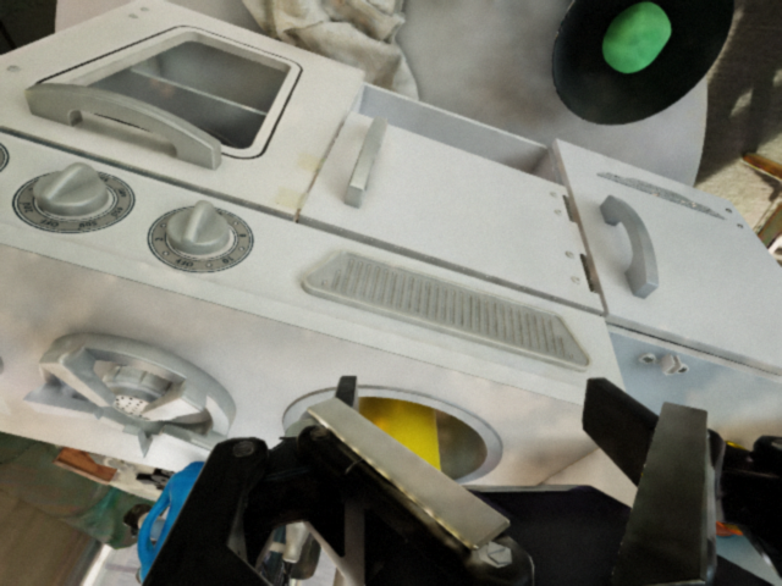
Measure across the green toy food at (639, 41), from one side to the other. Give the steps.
Physical span ≈ 6.1 cm
Opposite edges: (616, 17), (655, 57)
Apparent span = √((655 − 616)² + (57 − 17)²) = 56 px
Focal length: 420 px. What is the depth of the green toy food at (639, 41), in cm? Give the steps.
Distance from the camera = focal length × physical span / apparent span = 420 × 6.1 / 56 = 45.8 cm
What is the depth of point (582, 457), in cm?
29.0
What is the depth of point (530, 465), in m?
0.310
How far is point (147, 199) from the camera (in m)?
0.263
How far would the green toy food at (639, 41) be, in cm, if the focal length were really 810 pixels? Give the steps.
Distance from the camera = focal length × physical span / apparent span = 810 × 6.1 / 56 = 88.2 cm
